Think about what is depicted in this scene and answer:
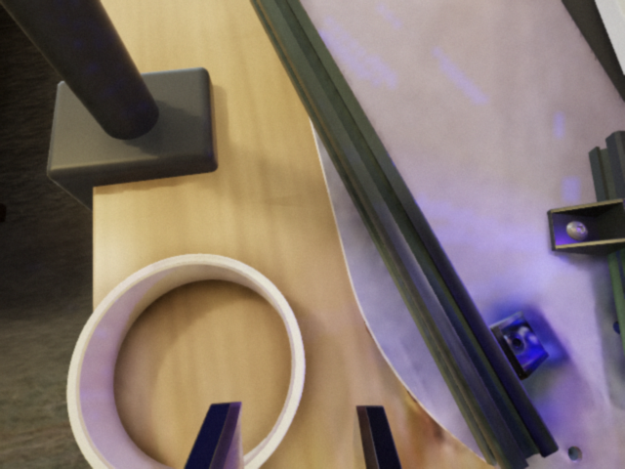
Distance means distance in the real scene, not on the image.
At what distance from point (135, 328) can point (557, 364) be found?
7.10 inches

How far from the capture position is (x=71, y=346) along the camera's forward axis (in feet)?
3.00

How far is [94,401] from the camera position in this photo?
0.463 feet

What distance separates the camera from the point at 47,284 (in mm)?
969

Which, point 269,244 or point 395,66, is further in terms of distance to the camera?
point 395,66

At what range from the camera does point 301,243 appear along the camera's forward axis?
7.11 inches

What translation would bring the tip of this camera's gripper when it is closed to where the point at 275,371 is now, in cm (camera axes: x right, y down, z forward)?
(-1.2, 0.6, 6.5)

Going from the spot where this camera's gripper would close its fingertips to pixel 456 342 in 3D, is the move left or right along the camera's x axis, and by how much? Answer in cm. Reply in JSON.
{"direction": "right", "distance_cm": 5.7}

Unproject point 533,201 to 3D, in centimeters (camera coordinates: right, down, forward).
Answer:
(10.7, -1.6, 18.2)

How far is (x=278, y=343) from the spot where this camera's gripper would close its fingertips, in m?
0.07

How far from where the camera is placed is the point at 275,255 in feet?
0.58

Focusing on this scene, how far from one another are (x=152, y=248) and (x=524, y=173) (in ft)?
0.61

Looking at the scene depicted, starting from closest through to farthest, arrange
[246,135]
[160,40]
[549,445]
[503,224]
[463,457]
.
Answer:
[549,445] → [463,457] → [503,224] → [246,135] → [160,40]

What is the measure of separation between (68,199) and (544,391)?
1.20 metres

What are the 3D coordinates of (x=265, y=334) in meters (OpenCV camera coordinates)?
(-0.021, 0.044, 0.165)

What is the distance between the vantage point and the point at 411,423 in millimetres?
153

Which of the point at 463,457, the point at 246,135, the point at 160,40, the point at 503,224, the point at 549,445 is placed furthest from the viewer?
the point at 160,40

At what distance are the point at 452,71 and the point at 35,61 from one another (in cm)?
150.1

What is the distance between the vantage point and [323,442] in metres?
0.15

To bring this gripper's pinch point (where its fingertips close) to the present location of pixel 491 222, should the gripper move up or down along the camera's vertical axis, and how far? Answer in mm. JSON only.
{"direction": "up", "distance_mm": 58}

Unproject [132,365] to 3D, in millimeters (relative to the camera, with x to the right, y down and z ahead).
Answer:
(-77, 56, 160)

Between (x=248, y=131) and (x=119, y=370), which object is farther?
(x=248, y=131)

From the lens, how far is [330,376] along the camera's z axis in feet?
0.52

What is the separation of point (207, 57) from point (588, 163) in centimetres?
21.5

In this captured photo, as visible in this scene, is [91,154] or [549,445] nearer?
[549,445]

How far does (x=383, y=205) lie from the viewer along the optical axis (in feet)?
0.52

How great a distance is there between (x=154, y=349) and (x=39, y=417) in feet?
3.16
